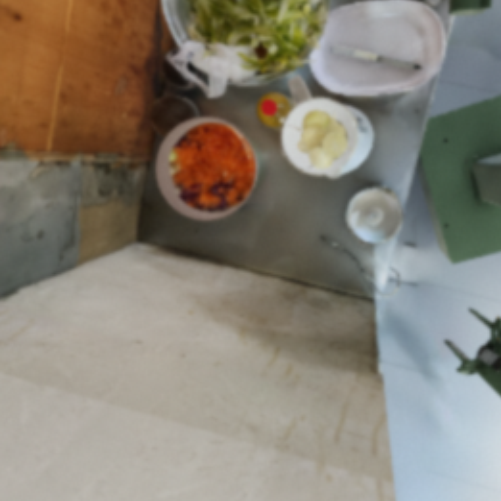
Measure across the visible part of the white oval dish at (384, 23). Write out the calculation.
Physical size ≈ 22.3 cm
Edges: (377, 0), (377, 94)
Apparent size = 94 - 0 = 94 px
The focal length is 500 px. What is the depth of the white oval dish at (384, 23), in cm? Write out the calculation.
Depth = focal length * physical size / apparent size = 500 * 22.3 / 94 = 118.6 cm
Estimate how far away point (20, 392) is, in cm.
62.9
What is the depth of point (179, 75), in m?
1.298
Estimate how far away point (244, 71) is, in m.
1.236
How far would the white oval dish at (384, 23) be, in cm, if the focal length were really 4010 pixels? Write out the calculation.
Depth = focal length * physical size / apparent size = 4010 * 22.3 / 94 = 951.3 cm
